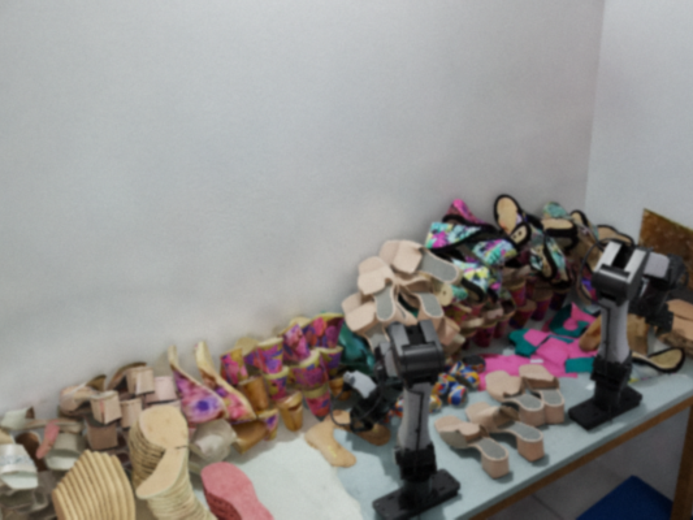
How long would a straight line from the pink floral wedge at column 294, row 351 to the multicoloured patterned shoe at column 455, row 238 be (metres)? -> That's roughly 0.60 meters.
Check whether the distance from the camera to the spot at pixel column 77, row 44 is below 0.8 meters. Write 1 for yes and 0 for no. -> 0
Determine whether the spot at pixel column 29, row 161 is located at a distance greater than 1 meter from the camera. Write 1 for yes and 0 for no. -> 1
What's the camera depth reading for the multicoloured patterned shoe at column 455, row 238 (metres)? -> Roughly 2.50 meters from the viewpoint.
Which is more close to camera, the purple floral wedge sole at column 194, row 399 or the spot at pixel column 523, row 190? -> The purple floral wedge sole at column 194, row 399 sits closer.
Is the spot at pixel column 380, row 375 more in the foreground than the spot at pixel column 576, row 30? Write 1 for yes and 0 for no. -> 1
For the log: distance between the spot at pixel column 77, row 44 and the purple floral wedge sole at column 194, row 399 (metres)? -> Roughly 0.82 meters in a straight line.
